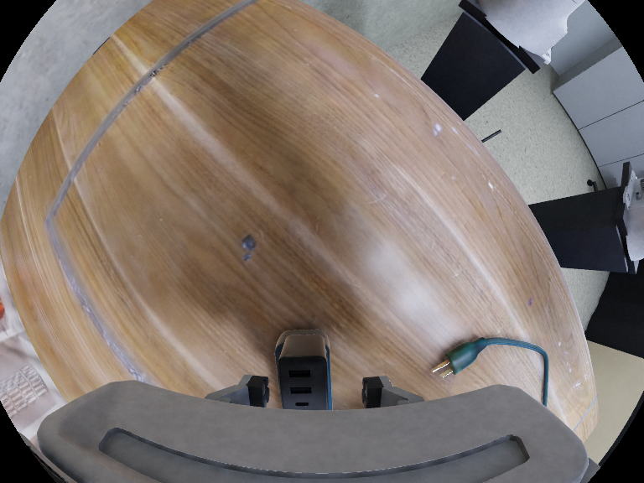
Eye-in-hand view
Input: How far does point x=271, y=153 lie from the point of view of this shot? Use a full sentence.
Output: From where the picture was taken, point x=271, y=153 is about 21.8 cm away.
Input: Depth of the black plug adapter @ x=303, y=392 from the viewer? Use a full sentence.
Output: Along the camera's viewing axis, the black plug adapter @ x=303, y=392 is 13.2 cm out.
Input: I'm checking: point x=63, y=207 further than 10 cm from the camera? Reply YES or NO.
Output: YES
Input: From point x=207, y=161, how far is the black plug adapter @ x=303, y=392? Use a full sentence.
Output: A string stretched from point x=207, y=161 to the black plug adapter @ x=303, y=392 would measure 21.6 cm.
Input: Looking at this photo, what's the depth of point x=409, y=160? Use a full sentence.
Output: Seen from the camera, point x=409, y=160 lies at a depth of 22.2 cm.
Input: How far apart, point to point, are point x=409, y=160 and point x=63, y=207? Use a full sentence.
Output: Point x=409, y=160 and point x=63, y=207 sit about 45.1 cm from each other.
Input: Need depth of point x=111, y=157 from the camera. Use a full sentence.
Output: From where the picture was taken, point x=111, y=157 is about 21.3 cm away.
